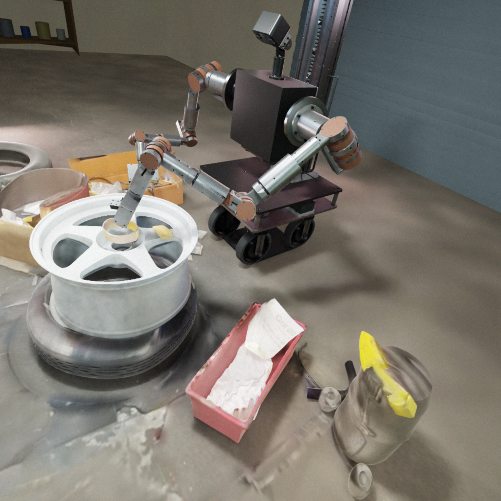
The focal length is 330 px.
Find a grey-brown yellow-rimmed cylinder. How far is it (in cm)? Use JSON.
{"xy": [381, 402], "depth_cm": 78.9}
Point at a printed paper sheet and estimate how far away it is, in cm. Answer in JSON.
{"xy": [271, 316], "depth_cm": 118.1}
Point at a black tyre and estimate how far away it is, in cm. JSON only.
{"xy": [93, 349], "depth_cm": 99.5}
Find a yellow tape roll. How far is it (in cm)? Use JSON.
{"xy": [130, 239], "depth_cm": 105.2}
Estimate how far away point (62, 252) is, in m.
1.145
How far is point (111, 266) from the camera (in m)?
1.054
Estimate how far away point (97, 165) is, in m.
1.825
